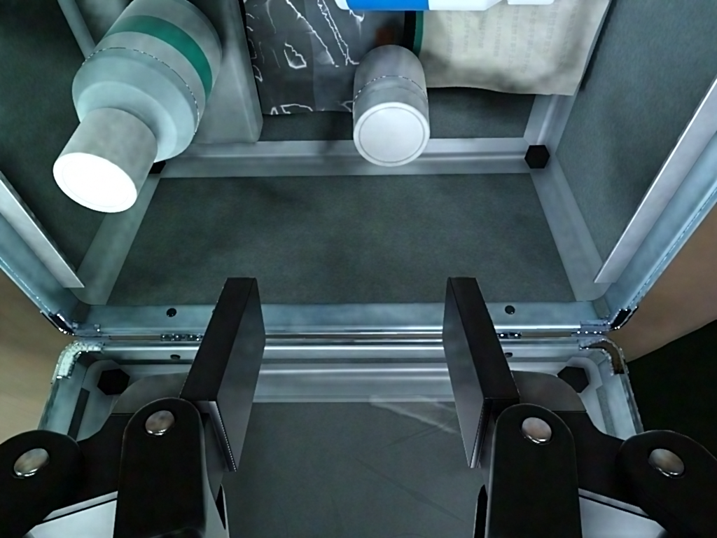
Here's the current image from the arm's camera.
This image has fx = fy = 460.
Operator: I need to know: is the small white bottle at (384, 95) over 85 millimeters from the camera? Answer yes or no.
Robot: yes
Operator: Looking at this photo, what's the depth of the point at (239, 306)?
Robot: 102 millimeters
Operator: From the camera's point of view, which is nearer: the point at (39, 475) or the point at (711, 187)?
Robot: the point at (39, 475)
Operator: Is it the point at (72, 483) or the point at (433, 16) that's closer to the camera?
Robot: the point at (72, 483)
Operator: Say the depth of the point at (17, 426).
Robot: 623 millimeters
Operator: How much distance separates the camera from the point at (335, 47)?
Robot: 214 millimeters
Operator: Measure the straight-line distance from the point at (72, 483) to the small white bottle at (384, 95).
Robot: 165 millimeters
